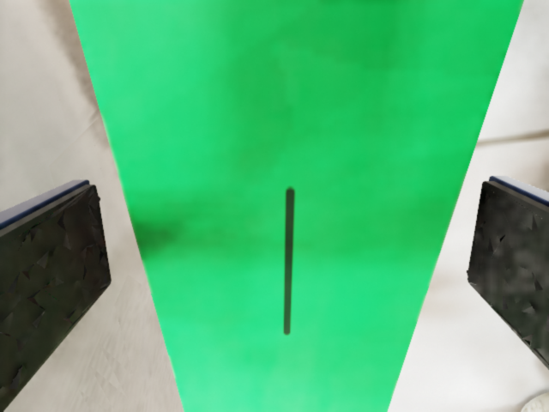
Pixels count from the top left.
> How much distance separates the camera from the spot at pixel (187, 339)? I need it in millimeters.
96 millimeters.
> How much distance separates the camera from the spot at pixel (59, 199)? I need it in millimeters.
76 millimeters.
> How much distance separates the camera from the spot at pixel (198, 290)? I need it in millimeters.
85 millimeters.
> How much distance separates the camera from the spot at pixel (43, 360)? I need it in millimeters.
68 millimeters.
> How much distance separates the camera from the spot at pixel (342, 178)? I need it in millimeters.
68 millimeters.
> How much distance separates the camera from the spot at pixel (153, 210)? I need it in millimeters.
73 millimeters.
